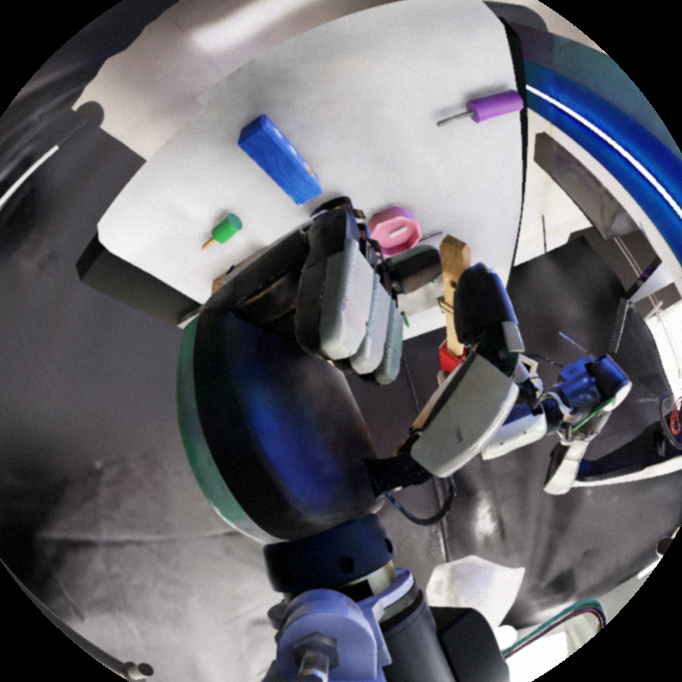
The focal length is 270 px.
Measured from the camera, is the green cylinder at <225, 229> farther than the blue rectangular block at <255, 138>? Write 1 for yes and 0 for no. 1
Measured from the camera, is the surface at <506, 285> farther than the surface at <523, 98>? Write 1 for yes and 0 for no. 1
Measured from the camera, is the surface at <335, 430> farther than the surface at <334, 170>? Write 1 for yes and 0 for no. 0
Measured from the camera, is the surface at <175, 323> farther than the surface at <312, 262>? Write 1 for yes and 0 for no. 1
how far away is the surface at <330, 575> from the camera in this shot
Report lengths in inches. 2.2
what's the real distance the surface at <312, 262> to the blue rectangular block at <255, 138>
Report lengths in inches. 5.0
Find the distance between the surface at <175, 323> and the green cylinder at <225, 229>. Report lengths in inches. 8.4
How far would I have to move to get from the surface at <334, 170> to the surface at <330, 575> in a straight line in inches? 9.8
